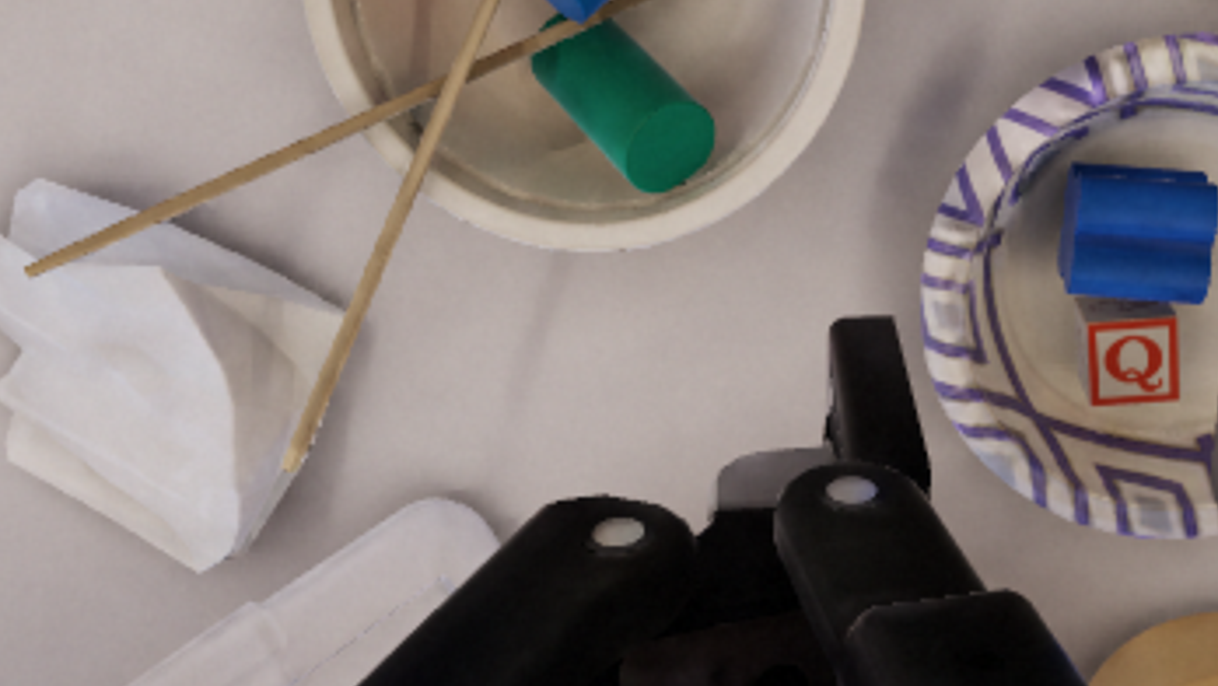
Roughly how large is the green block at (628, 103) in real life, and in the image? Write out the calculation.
Real span: about 5.4 cm
Edges: (569, 39), (693, 174)
Apparent span = sqrt((693 - 569)^2 + (174 - 39)^2) = 183 px
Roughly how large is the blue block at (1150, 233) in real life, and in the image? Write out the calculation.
Real span: about 4.2 cm
Edges: (1064, 226), (1214, 239)
Apparent span = sqrt((1214 - 1064)^2 + (239 - 226)^2) = 151 px
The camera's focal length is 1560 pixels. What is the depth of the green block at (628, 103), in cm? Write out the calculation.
Distance from the camera = focal length * real span / apparent span = 1560 * 5.4 / 183 = 46.0 cm
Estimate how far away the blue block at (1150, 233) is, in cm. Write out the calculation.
Distance from the camera = focal length * real span / apparent span = 1560 * 4.2 / 151 = 43.4 cm
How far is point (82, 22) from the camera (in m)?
0.497
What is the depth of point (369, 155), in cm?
50.1
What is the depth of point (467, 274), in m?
0.509
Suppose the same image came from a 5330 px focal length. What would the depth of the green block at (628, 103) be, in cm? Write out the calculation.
Distance from the camera = focal length * real span / apparent span = 5330 * 5.4 / 183 = 157.3 cm
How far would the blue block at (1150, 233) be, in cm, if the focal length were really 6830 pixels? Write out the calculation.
Distance from the camera = focal length * real span / apparent span = 6830 * 4.2 / 151 = 190.0 cm
